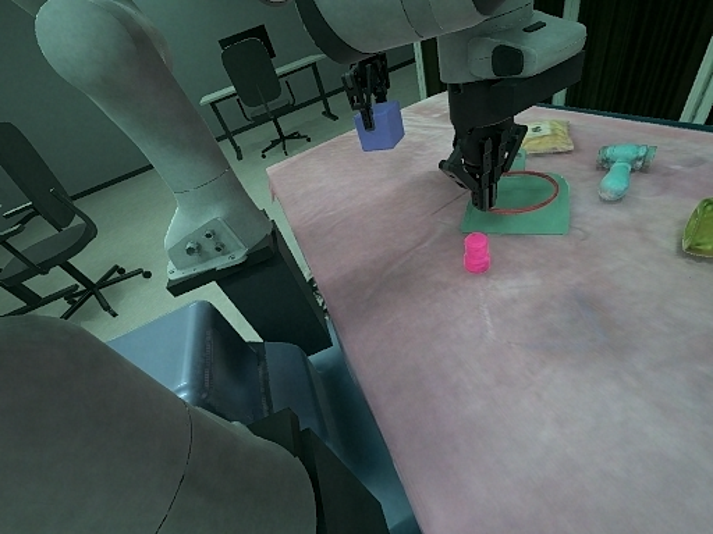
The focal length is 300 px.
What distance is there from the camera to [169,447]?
0.145 m

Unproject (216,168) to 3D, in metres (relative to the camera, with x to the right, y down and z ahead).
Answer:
(-0.237, -0.166, 0.509)

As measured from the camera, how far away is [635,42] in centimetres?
93.7

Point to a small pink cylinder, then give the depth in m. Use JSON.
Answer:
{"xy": [475, 262], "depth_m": 0.391}

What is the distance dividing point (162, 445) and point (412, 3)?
307 millimetres

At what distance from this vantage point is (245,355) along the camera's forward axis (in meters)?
0.536

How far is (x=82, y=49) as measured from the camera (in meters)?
0.323

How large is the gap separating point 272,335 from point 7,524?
641 mm

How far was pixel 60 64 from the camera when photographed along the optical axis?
33.1cm

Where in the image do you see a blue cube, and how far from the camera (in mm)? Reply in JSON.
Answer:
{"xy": [387, 139], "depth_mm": 569}

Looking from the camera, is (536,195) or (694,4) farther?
(694,4)

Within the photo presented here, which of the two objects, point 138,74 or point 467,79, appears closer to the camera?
point 467,79

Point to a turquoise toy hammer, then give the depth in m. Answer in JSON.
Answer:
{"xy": [619, 155], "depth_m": 0.462}

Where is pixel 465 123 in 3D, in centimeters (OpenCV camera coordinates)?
(12.2, -16.1, 33.6)

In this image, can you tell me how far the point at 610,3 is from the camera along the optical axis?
982 millimetres

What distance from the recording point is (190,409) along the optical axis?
0.590 ft

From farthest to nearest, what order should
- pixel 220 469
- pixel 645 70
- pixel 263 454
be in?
1. pixel 645 70
2. pixel 263 454
3. pixel 220 469

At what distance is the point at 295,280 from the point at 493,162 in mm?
434

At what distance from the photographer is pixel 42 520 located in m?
0.098

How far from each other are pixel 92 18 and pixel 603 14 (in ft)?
4.726
